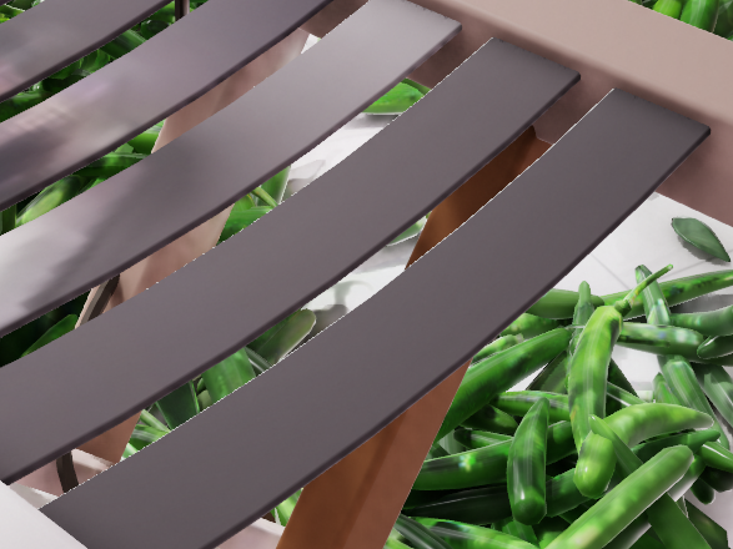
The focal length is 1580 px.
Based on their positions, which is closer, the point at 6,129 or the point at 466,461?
the point at 6,129

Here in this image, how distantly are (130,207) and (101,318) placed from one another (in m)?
0.044

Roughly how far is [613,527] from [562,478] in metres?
0.081

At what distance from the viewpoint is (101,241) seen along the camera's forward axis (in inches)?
15.06

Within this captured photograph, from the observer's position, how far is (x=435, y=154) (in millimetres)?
408

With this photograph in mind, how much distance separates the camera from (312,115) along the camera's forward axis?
423mm

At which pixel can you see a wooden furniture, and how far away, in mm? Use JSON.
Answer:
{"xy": [545, 66], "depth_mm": 430}

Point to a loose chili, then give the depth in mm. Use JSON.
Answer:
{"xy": [688, 287], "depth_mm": 912}

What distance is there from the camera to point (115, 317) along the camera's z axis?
1.178 feet

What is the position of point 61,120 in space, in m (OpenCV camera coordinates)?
(-0.082, -0.042, 0.424)

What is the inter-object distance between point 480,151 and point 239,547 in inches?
9.47

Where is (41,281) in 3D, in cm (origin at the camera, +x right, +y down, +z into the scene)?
(-7.6, 0.2, 36.8)

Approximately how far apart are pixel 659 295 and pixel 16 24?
1.712 ft

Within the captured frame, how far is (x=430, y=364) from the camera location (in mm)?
351

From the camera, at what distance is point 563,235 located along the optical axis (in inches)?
15.10

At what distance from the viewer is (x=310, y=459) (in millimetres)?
325

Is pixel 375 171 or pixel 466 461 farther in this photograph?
pixel 466 461

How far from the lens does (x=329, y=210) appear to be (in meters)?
0.393

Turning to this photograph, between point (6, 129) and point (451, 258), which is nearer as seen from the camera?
point (451, 258)
